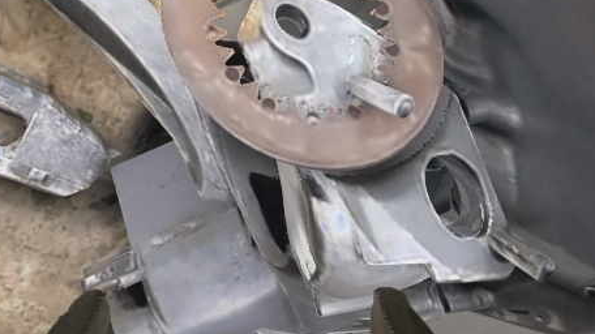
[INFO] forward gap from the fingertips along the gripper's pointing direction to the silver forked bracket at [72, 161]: 22cm.
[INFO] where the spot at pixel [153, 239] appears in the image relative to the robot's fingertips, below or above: Above.
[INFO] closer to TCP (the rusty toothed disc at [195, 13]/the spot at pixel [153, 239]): The rusty toothed disc at [195, 13].
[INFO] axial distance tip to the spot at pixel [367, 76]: 10cm.
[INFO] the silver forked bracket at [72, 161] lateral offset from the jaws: Left by 12cm.
